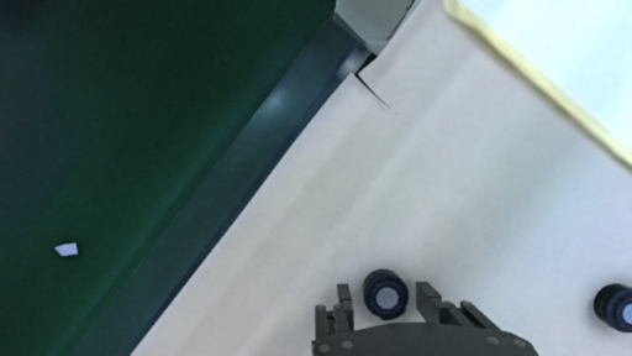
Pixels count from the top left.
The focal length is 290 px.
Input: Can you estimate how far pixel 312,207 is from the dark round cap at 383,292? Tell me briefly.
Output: approx 70 mm
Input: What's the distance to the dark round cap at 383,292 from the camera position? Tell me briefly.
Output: 184 mm or so.
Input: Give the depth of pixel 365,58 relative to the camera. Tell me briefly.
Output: About 188 mm from the camera.
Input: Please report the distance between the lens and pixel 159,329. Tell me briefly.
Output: Maybe 196 mm.
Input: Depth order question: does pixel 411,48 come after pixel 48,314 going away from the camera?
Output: no
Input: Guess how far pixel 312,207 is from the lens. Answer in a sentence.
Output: It's about 193 mm away.
